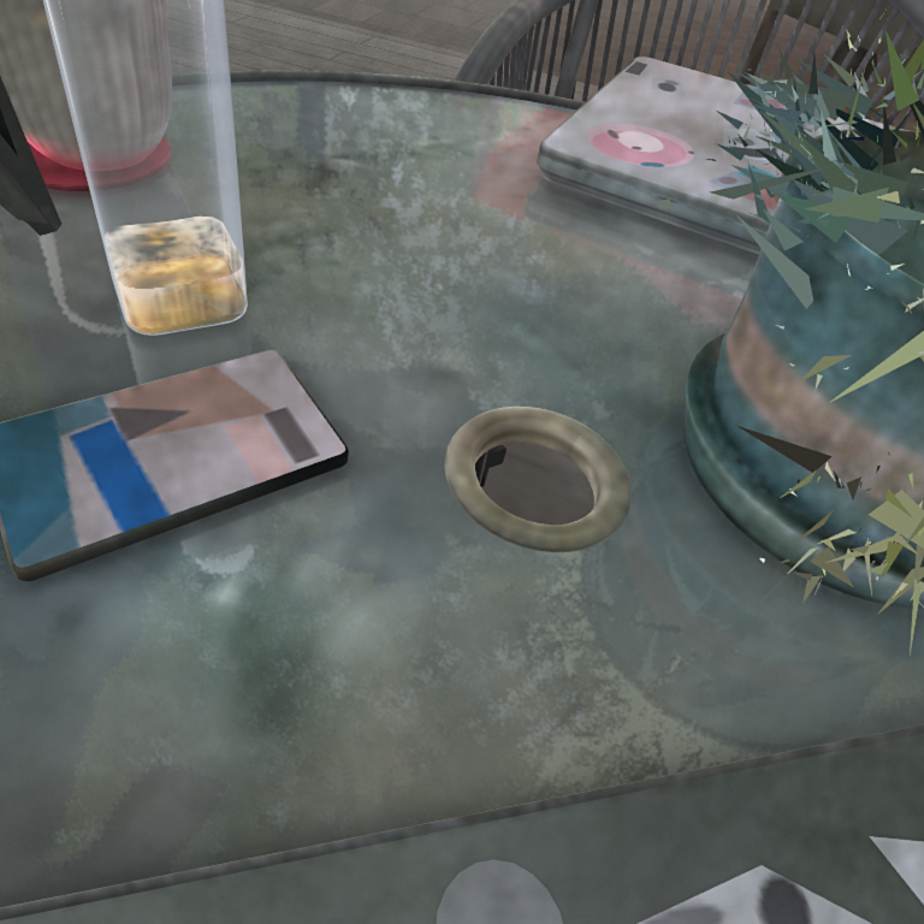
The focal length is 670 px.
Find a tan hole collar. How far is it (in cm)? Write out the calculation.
Pixel: (594, 456)
Opposite edges: (446, 448), (630, 510)
Apparent span = √((630 − 446)² + (510 − 448)²) = 194 px
Real span ≈ 6.9 cm
Distance = focal length × real span ÷ apparent span = 670 × 6.9 ÷ 194 = 23.8 cm
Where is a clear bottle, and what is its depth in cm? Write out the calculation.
Pixel: (169, 64)
Opposite edges: (84, 169), (236, 156)
Apparent span = √((236 − 84)² + (169 − 156)²) = 153 px
Real span ≈ 5.0 cm
Distance = focal length × real span ÷ apparent span = 670 × 5.0 ÷ 153 = 21.9 cm
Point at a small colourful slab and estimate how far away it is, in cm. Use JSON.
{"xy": [120, 485], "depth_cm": 21.1}
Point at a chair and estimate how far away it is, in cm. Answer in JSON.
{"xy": [523, 17], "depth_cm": 70.1}
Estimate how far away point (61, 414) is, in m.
0.228
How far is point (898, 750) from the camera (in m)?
0.162
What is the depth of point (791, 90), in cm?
20.9
